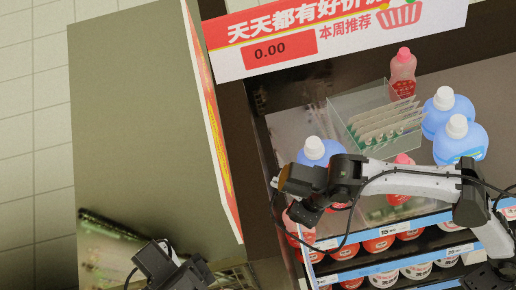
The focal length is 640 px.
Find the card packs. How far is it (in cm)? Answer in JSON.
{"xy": [400, 127], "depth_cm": 161.9}
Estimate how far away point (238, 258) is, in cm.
148.2
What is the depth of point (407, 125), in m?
1.656
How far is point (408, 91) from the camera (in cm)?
178.6
